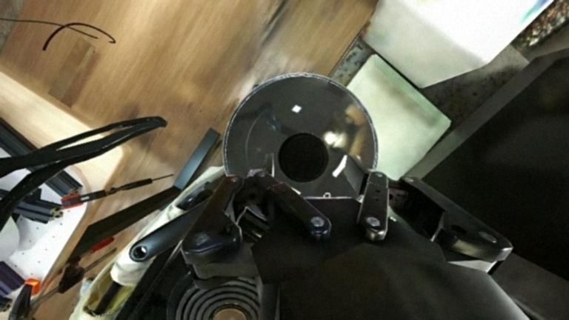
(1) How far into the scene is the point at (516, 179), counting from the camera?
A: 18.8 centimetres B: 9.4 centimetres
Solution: A
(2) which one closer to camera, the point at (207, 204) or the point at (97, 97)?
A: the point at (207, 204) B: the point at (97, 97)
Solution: A
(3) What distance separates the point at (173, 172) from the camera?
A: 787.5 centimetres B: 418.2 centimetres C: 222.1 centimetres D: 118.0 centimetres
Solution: D
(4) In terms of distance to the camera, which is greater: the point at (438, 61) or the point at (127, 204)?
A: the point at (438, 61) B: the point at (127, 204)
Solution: B
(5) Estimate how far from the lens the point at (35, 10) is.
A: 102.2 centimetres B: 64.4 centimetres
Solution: A
